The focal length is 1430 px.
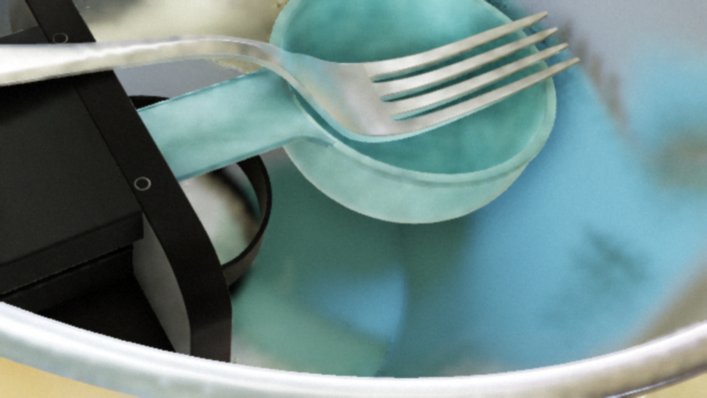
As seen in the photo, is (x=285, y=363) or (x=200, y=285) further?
(x=285, y=363)

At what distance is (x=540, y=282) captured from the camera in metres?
0.345

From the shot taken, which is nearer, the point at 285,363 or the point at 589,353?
the point at 589,353

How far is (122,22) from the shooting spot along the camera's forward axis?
0.391m

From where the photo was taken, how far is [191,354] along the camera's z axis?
0.293 meters

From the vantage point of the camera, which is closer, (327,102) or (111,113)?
(111,113)

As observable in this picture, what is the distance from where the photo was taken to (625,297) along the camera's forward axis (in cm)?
31.8

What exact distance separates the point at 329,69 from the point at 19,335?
192 mm

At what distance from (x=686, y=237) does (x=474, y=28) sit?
0.092m

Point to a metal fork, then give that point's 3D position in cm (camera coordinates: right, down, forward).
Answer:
(341, 94), at (-0.3, -2.5, 34.7)

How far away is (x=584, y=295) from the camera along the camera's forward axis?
1.085ft

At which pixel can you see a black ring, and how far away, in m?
[234, 265], 0.340 m

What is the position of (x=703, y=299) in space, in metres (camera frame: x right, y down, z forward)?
(0.069, 0.020, 0.283)

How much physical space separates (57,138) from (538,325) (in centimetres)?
12.0

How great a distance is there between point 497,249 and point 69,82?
119mm

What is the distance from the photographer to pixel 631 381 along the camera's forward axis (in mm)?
190

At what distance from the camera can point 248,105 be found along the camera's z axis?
32.9cm

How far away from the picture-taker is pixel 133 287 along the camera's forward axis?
0.313 meters

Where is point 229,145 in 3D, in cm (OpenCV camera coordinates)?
(-2.8, -1.2, 32.1)
